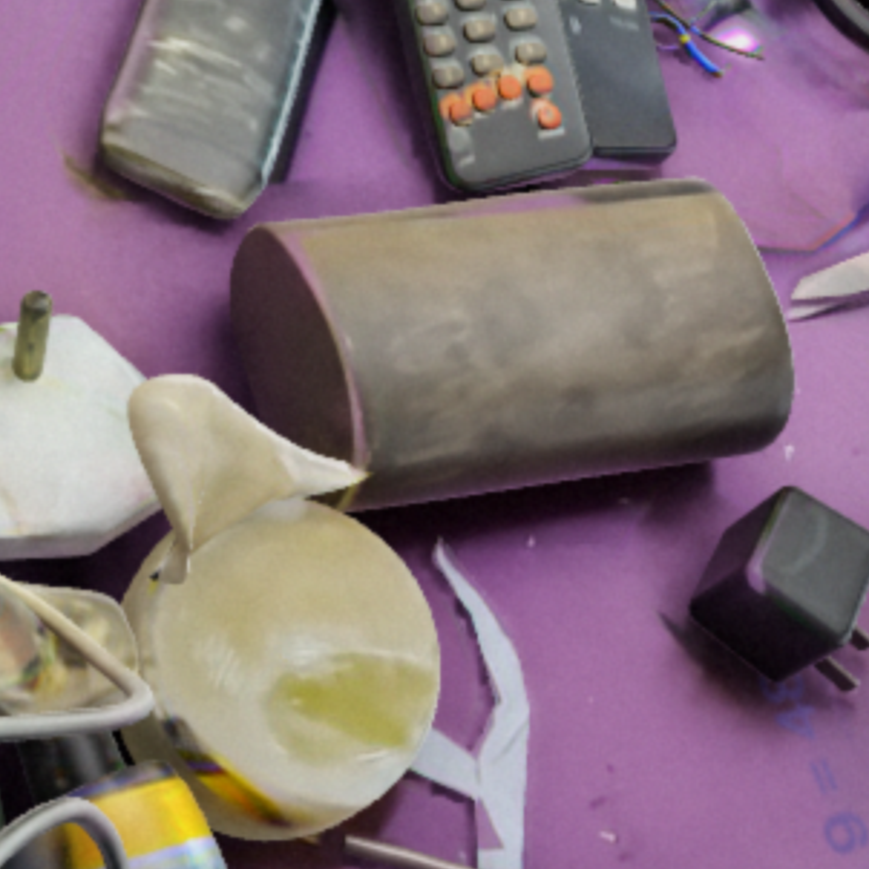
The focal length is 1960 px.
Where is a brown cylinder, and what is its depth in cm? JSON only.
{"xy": [355, 364], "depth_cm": 40.4}
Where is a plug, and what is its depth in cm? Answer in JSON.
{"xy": [44, 458], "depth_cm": 39.5}
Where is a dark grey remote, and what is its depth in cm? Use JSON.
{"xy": [458, 1], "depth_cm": 50.3}
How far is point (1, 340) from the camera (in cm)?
40.5
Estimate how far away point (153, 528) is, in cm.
41.5
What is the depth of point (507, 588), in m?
0.444
